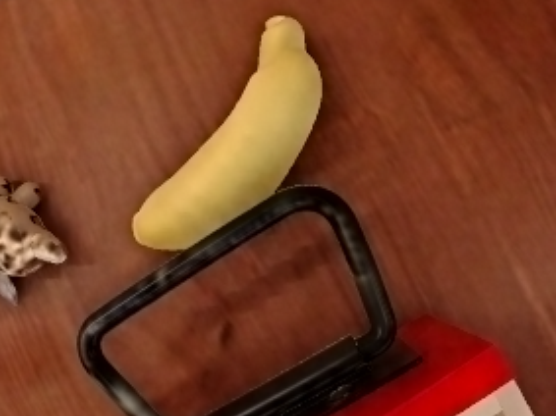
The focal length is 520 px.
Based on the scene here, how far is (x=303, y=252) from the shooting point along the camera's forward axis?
19.4cm

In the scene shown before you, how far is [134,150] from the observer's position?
0.207 m

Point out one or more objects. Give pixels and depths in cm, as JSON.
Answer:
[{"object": "yellow banana", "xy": [278, 140], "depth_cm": 17.4}]

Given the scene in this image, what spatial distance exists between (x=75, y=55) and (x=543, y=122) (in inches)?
8.07

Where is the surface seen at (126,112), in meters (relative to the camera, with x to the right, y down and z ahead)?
(-0.064, -0.040, 0.210)

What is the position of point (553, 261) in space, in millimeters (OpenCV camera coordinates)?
(109, 21, 183)

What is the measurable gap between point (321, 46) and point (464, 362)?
14.5 cm

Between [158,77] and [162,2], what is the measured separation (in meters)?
0.036

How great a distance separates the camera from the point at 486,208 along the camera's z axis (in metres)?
0.189

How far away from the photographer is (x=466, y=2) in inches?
7.96

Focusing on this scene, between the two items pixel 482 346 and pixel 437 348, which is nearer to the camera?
pixel 482 346

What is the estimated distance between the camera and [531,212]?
18.7cm

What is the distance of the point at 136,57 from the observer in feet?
0.699

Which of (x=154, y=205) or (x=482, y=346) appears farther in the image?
(x=154, y=205)

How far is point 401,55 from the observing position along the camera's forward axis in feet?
0.660

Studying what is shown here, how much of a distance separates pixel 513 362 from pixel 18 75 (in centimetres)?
25.0

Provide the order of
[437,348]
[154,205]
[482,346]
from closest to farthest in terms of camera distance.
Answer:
[482,346] < [437,348] < [154,205]

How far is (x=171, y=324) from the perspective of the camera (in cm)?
19.6
